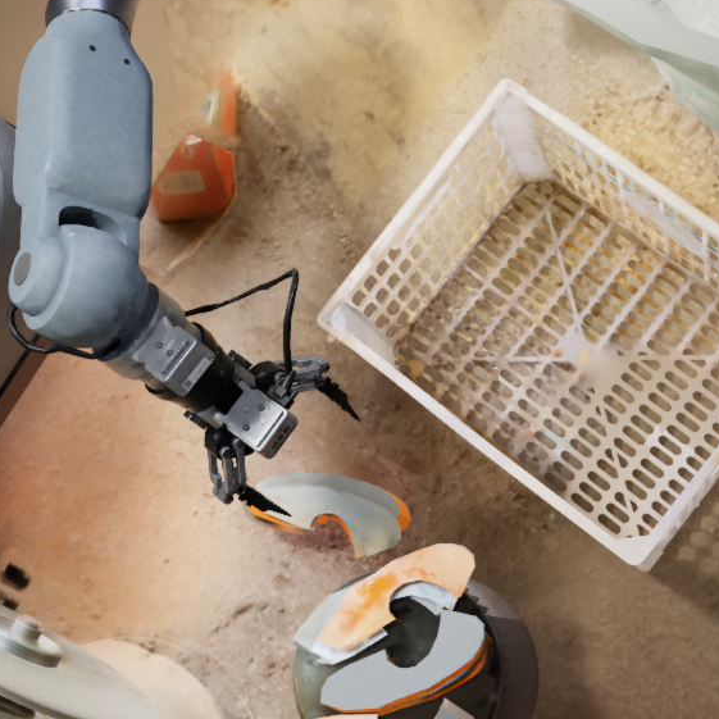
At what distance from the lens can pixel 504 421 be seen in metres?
1.703

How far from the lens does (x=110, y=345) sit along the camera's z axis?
1.246 m

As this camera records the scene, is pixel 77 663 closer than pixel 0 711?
No

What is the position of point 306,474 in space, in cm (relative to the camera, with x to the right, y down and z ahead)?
(-5.6, 12.3, 169.0)

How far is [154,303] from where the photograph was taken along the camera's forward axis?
124.9 cm

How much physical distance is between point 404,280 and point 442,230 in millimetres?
66

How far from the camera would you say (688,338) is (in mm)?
1675

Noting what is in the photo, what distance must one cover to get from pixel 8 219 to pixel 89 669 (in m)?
0.520

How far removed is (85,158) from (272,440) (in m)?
0.267

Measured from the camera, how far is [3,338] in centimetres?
171.0

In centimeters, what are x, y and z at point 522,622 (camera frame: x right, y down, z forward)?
(17.1, 27.7, 166.1)

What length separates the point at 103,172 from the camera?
49.22 inches

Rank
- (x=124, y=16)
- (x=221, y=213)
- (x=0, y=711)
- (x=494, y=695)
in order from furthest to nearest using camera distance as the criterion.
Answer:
(x=221, y=213) > (x=494, y=695) > (x=124, y=16) > (x=0, y=711)

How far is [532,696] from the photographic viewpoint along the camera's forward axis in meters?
1.624

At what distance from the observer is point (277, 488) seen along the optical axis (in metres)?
1.687

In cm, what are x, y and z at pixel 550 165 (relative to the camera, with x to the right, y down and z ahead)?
(20.5, -20.8, 169.4)

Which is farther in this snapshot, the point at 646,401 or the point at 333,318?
the point at 646,401

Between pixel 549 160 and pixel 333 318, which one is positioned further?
pixel 549 160

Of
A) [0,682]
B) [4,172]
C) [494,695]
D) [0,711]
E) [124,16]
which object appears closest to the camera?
[0,682]

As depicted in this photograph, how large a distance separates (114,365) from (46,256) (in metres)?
0.110

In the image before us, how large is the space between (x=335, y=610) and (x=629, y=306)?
479 mm

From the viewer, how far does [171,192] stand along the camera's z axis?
1843 millimetres

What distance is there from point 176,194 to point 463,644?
67.7 cm
